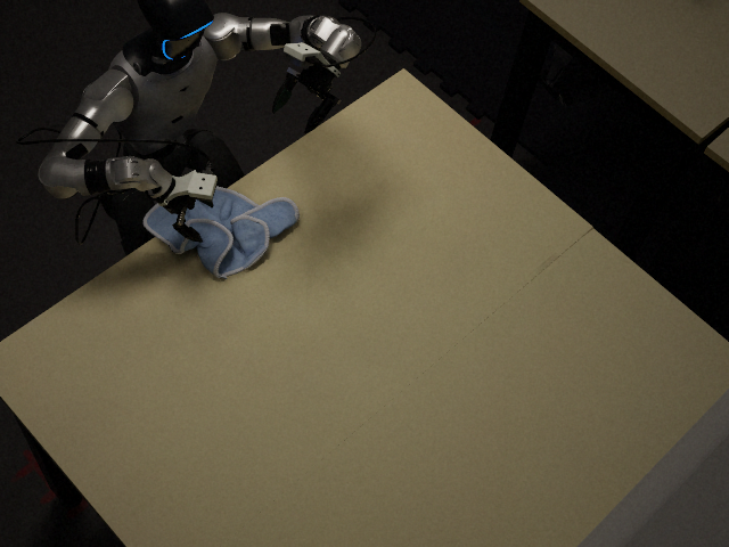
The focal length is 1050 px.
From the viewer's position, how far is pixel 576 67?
3591mm

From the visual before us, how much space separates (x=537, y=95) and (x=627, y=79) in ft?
3.158

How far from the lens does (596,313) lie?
2.203m

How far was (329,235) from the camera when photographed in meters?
2.248

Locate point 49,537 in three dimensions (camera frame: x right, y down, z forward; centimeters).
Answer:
(-79.0, 66.2, 263.6)

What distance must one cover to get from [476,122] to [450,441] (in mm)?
1659

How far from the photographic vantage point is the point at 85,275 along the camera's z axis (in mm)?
3033

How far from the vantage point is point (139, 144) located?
2232 millimetres

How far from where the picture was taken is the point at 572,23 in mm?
2640

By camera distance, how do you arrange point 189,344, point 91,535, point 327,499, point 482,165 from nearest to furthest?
point 327,499 < point 189,344 < point 482,165 < point 91,535

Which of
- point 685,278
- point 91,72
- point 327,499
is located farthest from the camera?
point 91,72

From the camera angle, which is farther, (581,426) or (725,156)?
(725,156)

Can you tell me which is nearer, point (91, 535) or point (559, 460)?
point (559, 460)

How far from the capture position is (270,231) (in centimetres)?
221.6

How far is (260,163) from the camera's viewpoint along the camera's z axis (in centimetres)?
329.2

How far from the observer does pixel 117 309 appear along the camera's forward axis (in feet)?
6.933

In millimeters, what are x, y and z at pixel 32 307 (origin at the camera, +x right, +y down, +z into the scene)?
(-937, 95, 2965)

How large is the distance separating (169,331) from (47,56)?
5.604 ft

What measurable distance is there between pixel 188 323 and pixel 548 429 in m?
0.745

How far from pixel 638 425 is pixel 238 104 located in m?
1.843

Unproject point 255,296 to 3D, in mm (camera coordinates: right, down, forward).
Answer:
(-223, 48, 2155)

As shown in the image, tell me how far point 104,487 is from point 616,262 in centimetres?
115.9

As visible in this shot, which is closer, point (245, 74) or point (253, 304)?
point (253, 304)
